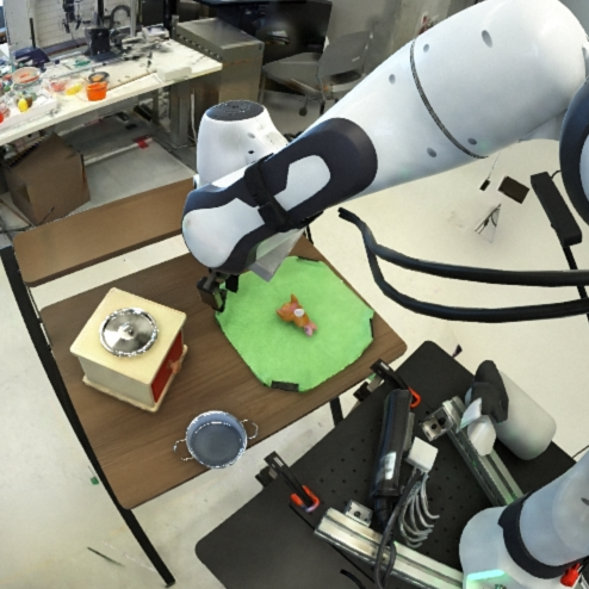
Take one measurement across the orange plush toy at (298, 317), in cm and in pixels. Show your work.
Real size ≈ 7.6 cm
Edges: (285, 304), (312, 331)
Size in pixels = √((312 - 285)² + (331 - 304)²) = 38 px
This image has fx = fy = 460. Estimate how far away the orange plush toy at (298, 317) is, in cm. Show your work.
Distance from the camera = focal length × real size / size in pixels = 460 × 7.6 / 38 = 92.0 cm
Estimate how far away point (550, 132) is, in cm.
27.9
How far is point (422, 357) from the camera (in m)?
0.872
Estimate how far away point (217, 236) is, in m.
0.439
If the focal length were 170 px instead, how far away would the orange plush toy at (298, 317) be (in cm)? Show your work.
Distance from the camera = focal length × real size / size in pixels = 170 × 7.6 / 38 = 34.0 cm
